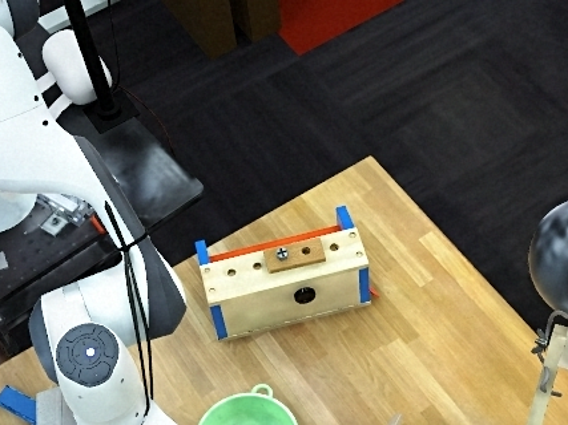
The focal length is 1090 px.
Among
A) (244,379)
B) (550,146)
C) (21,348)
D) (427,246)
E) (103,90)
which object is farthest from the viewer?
(550,146)

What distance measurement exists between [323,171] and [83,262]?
45.21 inches

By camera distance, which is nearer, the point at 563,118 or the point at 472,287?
the point at 472,287

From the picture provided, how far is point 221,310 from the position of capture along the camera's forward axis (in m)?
1.649

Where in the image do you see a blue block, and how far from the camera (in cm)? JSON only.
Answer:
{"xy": [8, 393], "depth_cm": 168.4}

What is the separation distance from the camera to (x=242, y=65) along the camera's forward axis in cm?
311.8

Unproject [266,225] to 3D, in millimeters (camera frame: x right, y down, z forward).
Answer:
(-29, 21, 1849)

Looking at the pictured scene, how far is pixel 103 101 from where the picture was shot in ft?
6.495

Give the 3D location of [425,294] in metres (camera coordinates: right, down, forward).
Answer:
(0.225, 0.130, 1.744)

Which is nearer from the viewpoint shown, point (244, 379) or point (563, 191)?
point (244, 379)

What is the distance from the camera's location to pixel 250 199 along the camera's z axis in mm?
2835

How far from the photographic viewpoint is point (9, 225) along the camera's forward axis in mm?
1804

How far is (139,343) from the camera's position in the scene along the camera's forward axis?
1.250 metres

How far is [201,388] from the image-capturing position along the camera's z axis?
1678 mm

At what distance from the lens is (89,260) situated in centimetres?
182.6

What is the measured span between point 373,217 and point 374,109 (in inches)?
46.46

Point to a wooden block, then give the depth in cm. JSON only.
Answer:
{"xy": [295, 253], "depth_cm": 165.2}

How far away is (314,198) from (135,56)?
1.456m

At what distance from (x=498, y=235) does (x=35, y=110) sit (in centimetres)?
171.2

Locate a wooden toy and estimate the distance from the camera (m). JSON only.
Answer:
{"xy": [294, 298], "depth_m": 1.656}
